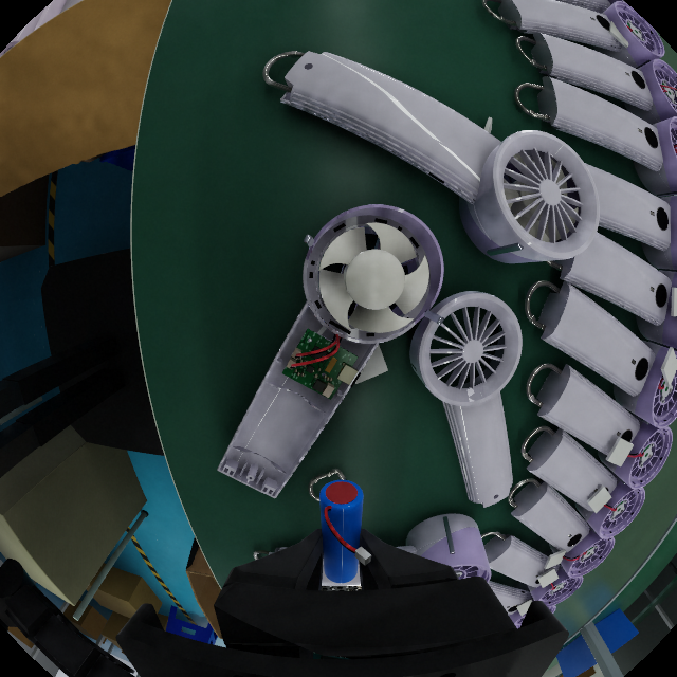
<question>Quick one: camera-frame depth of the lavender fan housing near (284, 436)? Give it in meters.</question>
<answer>About 0.172 m.</answer>
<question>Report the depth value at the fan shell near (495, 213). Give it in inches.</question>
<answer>About 4.5 in.</answer>
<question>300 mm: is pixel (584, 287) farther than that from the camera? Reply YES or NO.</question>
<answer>NO.</answer>
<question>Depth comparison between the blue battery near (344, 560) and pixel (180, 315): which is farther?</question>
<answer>Pixel (180, 315).</answer>
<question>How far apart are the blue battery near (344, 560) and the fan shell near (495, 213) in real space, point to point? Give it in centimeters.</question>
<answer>About 17.4 cm.</answer>
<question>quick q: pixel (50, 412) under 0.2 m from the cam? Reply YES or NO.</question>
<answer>NO.</answer>
